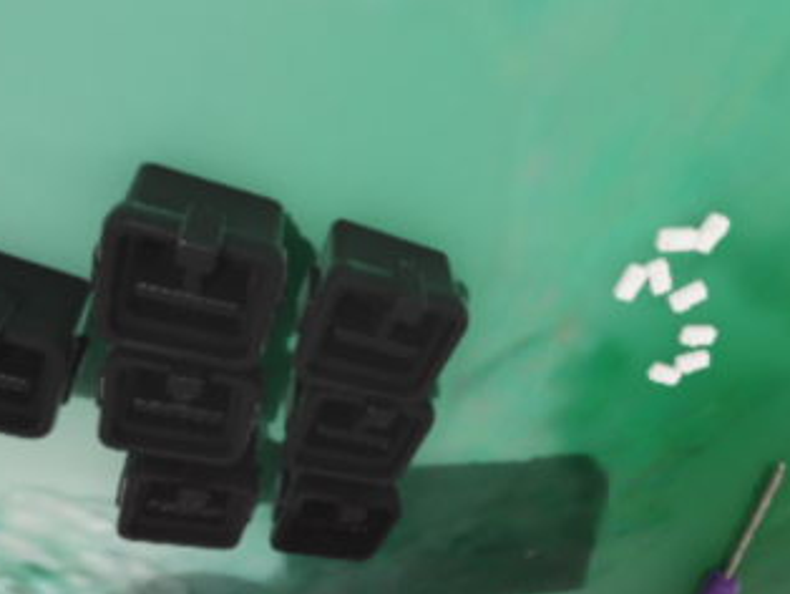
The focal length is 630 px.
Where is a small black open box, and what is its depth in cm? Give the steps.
Pixel: (368, 429)
Endpoints: (284, 422), (419, 442)
Apparent size = sqrt((419 - 284)^2 + (442 - 422)^2) = 136 px
True size: about 3.1 cm
Distance = focal length * true size / apparent size = 630 * 3.1 / 136 = 14.4 cm
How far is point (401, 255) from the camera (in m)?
0.13
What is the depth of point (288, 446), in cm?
14.4
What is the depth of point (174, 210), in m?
0.11
